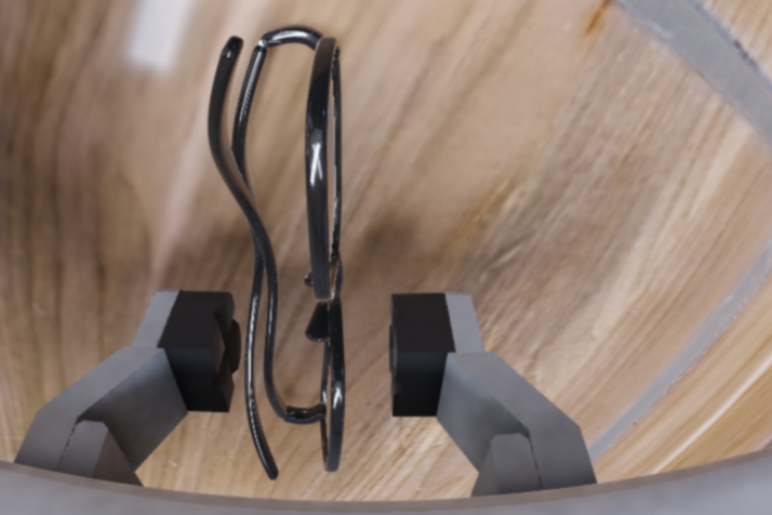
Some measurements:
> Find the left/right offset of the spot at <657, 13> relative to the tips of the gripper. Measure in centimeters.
10 centimeters to the right.
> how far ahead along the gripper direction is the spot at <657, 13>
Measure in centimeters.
Roughly 6 centimeters.
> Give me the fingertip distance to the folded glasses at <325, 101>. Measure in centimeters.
Roughly 4 centimeters.
